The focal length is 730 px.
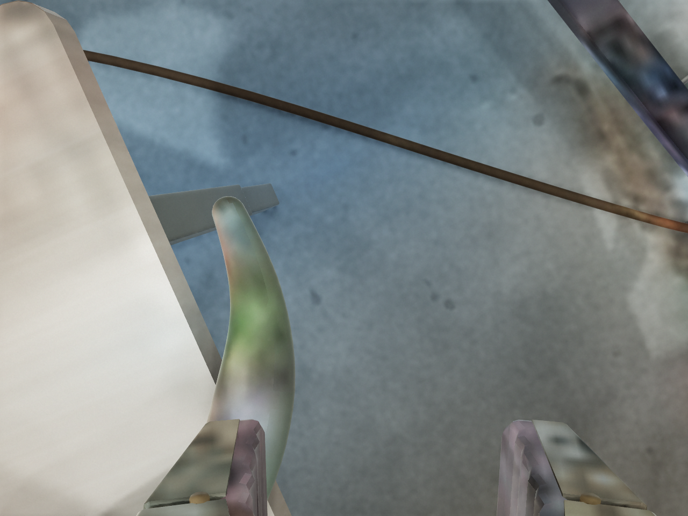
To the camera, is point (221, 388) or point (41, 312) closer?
point (221, 388)

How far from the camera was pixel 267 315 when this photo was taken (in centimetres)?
19.7

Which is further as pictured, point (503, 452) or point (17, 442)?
point (17, 442)

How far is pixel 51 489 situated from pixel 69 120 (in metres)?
0.110

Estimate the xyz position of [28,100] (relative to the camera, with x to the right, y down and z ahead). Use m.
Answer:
(-0.089, -0.044, 0.206)

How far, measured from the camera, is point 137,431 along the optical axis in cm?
21.6

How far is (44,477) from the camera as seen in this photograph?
0.221 m

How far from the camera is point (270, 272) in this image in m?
0.203

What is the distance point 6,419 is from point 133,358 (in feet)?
0.147

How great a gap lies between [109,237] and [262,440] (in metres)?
0.090

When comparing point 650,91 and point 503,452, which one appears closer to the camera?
point 503,452

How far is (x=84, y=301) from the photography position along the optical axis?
21.2 centimetres

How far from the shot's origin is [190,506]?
0.114 metres

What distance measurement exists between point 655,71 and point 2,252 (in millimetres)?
469

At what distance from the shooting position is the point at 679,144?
53.2 cm

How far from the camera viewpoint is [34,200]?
0.687ft

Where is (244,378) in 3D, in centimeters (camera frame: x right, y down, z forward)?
(-2.6, 3.1, 19.0)
